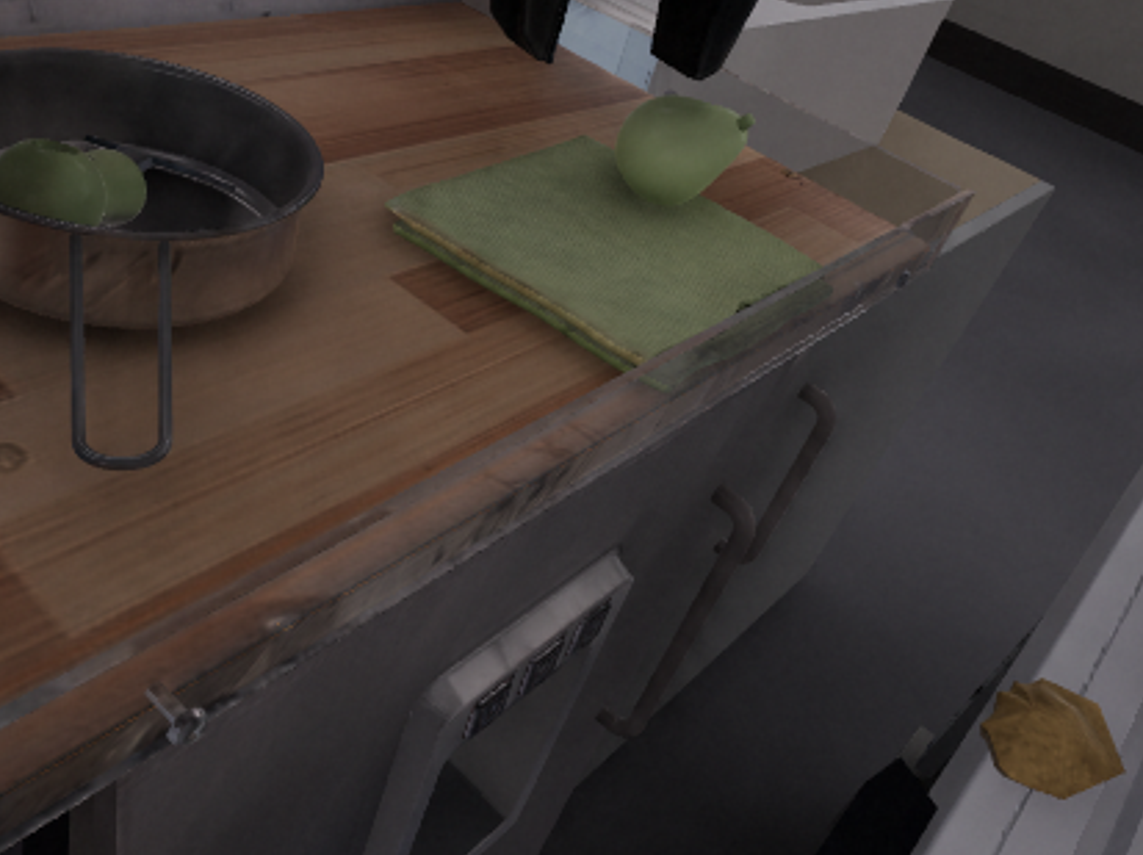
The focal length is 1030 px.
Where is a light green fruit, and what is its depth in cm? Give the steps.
Position in the image: (657, 167)
Edge pixels: (617, 134), (727, 166)
Apparent size = sqrt((727 - 617)^2 + (166 - 134)^2) = 115 px
Real size: about 3.7 cm
Depth = focal length * real size / apparent size = 1030 * 3.7 / 115 = 33.1 cm
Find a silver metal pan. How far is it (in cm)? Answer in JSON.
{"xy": [231, 250], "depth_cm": 23.6}
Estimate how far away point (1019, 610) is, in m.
1.13
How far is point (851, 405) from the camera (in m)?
0.69
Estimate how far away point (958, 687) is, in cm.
101.1
